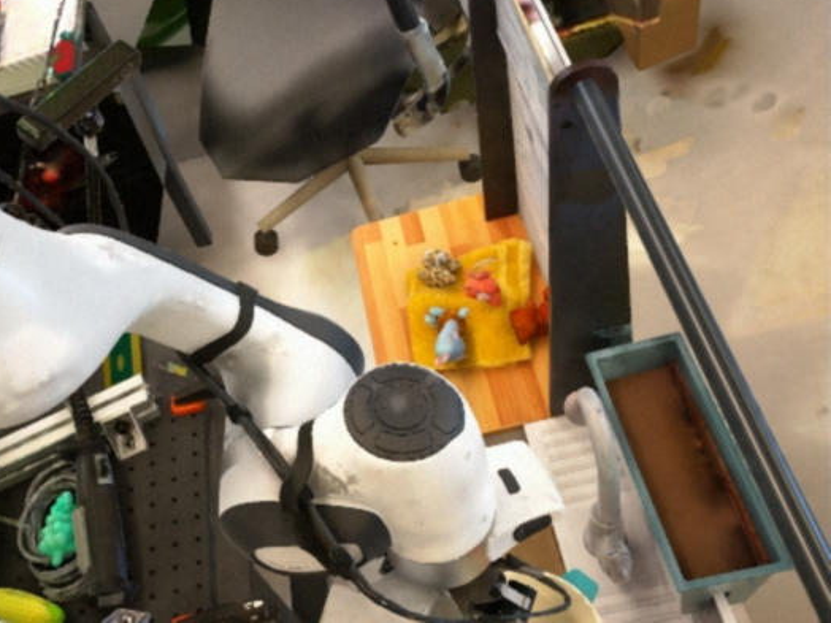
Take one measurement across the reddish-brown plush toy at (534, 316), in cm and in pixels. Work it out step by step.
True span ≈ 5.3 cm
Endpoints: (527, 299), (543, 337)
Span in pixels = √((543 - 527)² + (337 - 299)²) = 41 px
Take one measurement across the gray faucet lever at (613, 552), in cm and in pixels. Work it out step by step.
True span ≈ 4.9 cm
Endpoints: (612, 534), (616, 582)
Span in pixels = √((616 - 612)² + (582 - 534)²) = 48 px
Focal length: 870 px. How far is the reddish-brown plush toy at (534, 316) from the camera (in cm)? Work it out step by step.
Distance from the camera = focal length × true span / span in pixels = 870 × 5.3 / 41 = 112.5 cm
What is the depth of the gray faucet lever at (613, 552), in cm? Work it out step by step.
Distance from the camera = focal length × true span / span in pixels = 870 × 4.9 / 48 = 88.8 cm
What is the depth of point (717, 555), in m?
0.811
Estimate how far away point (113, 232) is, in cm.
51.6
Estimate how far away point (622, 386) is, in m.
0.935
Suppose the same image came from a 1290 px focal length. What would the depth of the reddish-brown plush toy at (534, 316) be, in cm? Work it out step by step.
Distance from the camera = focal length × true span / span in pixels = 1290 × 5.3 / 41 = 166.8 cm
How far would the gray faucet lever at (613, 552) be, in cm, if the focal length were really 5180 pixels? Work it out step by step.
Distance from the camera = focal length × true span / span in pixels = 5180 × 4.9 / 48 = 528.8 cm
